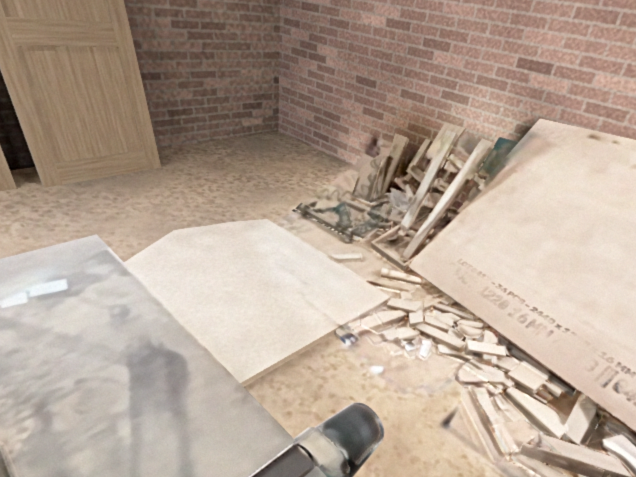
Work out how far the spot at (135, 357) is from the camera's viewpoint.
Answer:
About 0.71 m.
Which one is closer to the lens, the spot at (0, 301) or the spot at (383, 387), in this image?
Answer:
The spot at (0, 301).
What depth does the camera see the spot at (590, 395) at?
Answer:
About 1.50 m.
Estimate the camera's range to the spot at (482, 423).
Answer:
About 1.51 m.
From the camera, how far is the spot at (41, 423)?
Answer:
About 0.60 m.
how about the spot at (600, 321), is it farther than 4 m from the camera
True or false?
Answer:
False.
